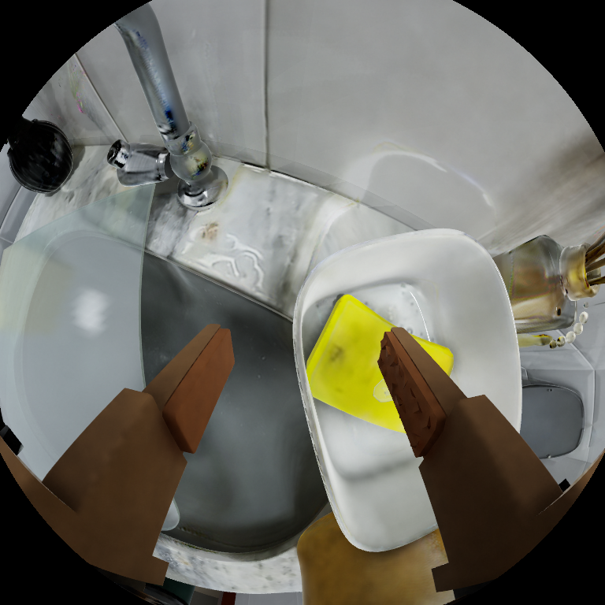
Question: Tell me how far into the scene the spot at [184, 279] sits, measured from the camera. Measure in centimeters. Tell me briefly.
Answer: About 24.8 centimeters.

Question: Tell me how far into the scene the chrome faucet lever at [128, 156] sits, measured from the camera. Measure in centimeters. Tell me briefly.
Answer: About 12.7 centimeters.

Question: Tell me how far into the scene the glass reed diffuser at [544, 282] sits, measured from the camera. Measure in centimeters. Tell me briefly.
Answer: About 9.0 centimeters.

Question: Tell me how far into the scene the spot at [384, 494] sits, measured from the camera. Measure in centimeters. Tell me briefly.
Answer: About 12.8 centimeters.

Question: Tell me how far into the scene the spot at [159, 299] sits, measured from the camera. Measure in centimeters. Tell me briefly.
Answer: About 29.9 centimeters.

